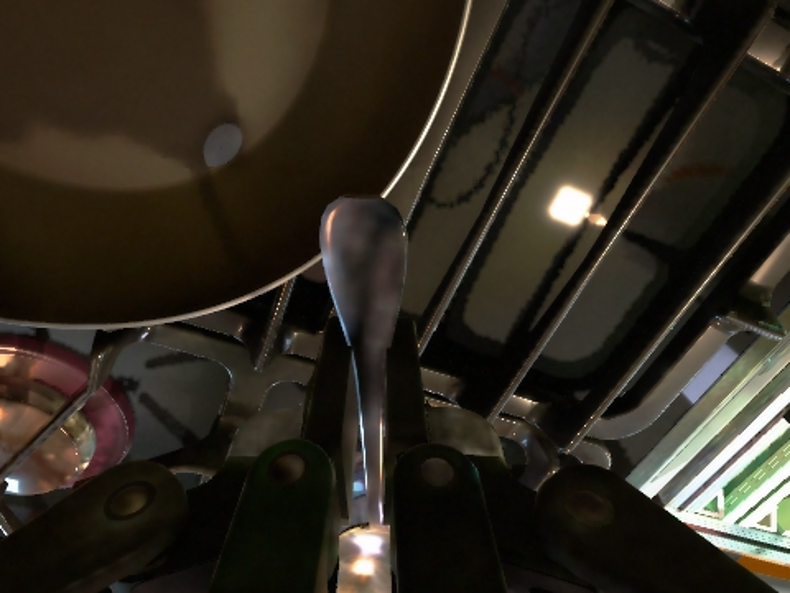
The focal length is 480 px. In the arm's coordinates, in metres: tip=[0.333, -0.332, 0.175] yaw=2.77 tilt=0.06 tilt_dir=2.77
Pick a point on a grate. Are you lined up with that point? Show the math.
Grate: pixel (731, 17)
Spot straight below the gripper: (363, 181)
Offset right in the picture ~ 0.126 m
Offset up in the picture ~ 0.066 m
Picture right, in the arm's axes = (cos(yaw), sin(yaw)) = (cos(2.77), sin(2.77)) = (-0.932, 0.363)
Picture up, in the arm's axes = (-sin(yaw), cos(yaw)) = (-0.363, -0.932)
Move = offset right * picture right + offset up * picture up = 0.126 * (-0.932, 0.363) + 0.066 * (-0.363, -0.932) = (-0.141, -0.016) m
Target = tip + move = (0.333, -0.332) + (-0.141, -0.016) = (0.192, -0.348) m
Length of the move = sqrt((-0.141)**2 + (-0.016)**2) = 0.142 m
Lined up (within 0.02 m)? 0.142 >= 0.02, so no
